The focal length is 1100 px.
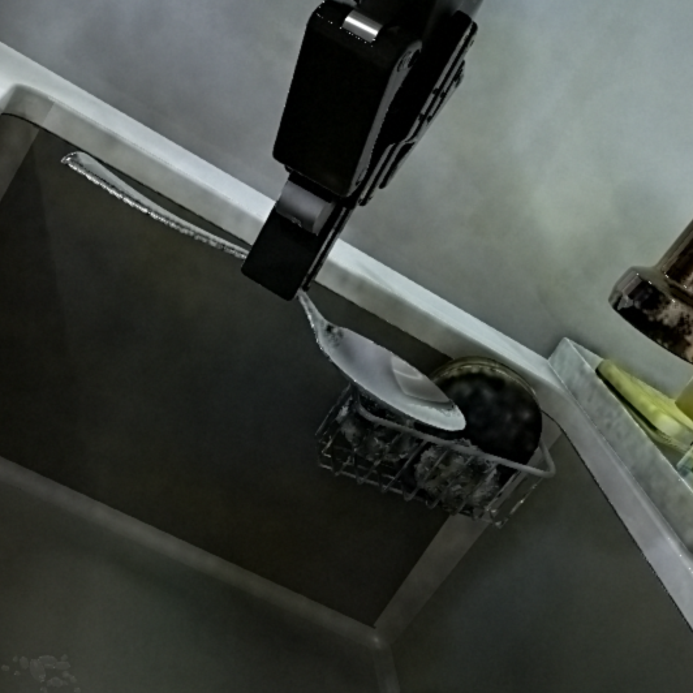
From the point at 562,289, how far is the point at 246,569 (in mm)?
300

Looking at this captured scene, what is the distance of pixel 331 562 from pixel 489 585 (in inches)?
4.66

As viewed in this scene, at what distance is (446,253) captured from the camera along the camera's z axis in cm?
77.1

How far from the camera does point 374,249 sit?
0.764 meters

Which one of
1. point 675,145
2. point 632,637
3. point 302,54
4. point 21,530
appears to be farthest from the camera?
point 675,145

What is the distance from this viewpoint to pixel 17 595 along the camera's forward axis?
630 millimetres

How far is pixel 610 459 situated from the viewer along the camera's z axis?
67.0cm

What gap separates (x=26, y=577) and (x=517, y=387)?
0.318 m

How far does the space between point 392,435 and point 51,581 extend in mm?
223

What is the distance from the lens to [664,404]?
0.740 metres

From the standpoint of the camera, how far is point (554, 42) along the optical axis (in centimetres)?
72.2

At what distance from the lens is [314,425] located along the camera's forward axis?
73.7 centimetres

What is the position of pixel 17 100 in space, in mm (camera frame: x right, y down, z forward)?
(-188, -141, 630)

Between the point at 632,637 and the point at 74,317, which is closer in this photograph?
the point at 632,637

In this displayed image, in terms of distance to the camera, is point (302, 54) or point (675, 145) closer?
point (302, 54)

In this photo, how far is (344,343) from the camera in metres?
0.379

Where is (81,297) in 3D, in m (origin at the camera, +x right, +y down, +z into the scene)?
(-0.165, -0.030, 0.686)
